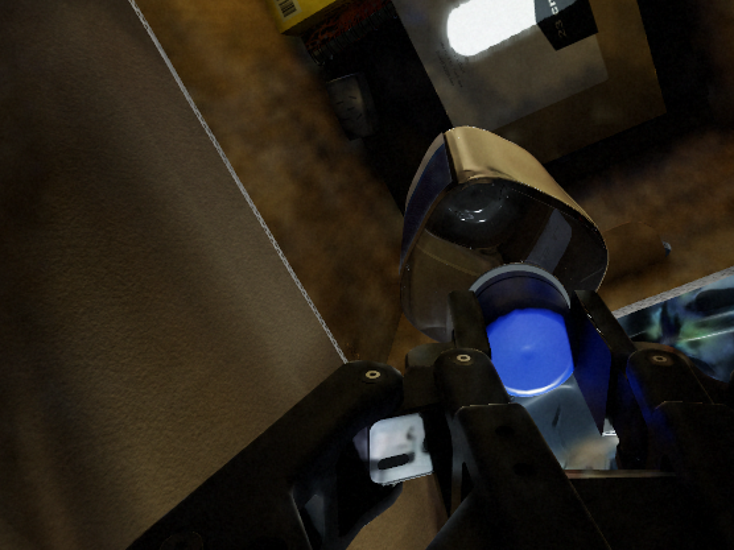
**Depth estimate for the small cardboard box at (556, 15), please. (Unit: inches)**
16.6 in

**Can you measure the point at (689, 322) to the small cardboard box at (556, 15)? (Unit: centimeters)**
40.3 cm

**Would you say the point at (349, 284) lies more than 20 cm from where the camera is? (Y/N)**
Y

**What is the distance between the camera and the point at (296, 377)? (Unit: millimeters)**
417 mm

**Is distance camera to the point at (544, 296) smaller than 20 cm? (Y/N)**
Y

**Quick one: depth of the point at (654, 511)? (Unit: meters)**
0.085 m

